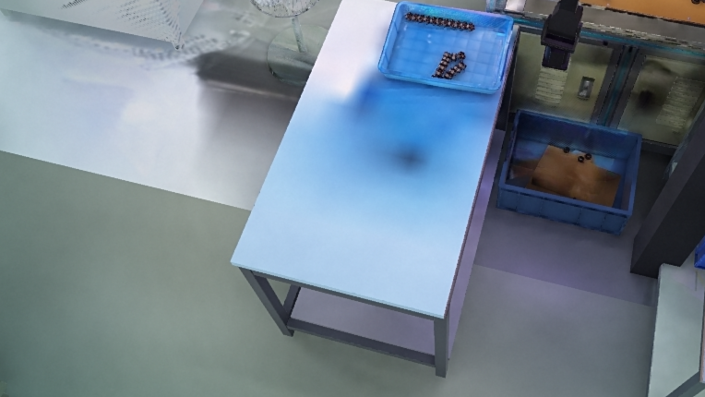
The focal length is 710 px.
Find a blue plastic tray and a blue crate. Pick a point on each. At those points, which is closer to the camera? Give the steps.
Blue plastic tray: at (406, 62), depth ≈ 222.3 cm
Blue crate: at (543, 150), depth ≈ 286.1 cm
Comparison: 222.3 < 286.1
Answer: blue plastic tray
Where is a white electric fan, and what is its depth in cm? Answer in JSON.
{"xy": [297, 59], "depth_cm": 309.9}
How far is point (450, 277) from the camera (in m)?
1.863
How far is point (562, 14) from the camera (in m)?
1.663
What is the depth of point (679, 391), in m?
1.892
